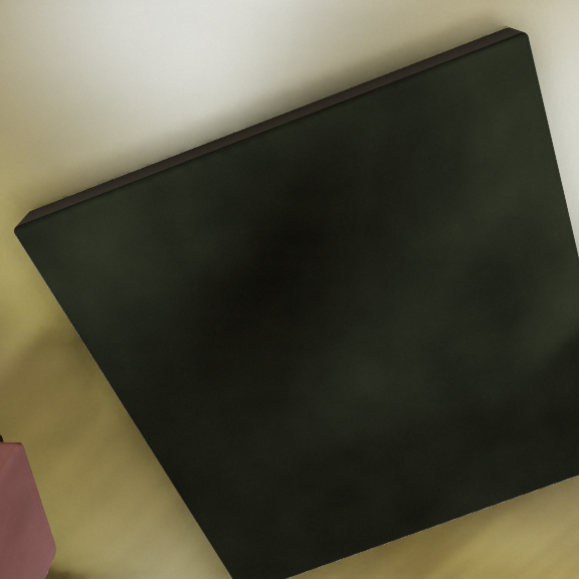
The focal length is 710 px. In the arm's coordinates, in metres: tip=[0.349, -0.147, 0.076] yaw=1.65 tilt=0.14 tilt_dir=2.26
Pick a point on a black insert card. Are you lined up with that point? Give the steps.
Black insert card: at (383, 304)
Going straight down, the gripper lands at: (347, 355)
Offset right in the picture ≈ 0.006 m
Offset up in the picture ≈ 0.009 m
Picture right, in the arm's axes = (cos(yaw), sin(yaw)) = (cos(1.65), sin(1.65)) = (-0.079, 0.997)
Picture up, in the arm's axes = (-sin(yaw), cos(yaw)) = (-0.997, -0.079)
Move = offset right × picture right + offset up × picture up = 0.006 × (-0.079, 0.997) + 0.009 × (-0.997, -0.079) = (-0.009, 0.005) m
New position = tip + move = (0.349, -0.147) + (-0.009, 0.005) = (0.340, -0.142) m
Length of the move = √((-0.009)² + 0.005²) = 0.010 m
Lined up (within 0.02 m)? 0.010 < 0.02, so yes
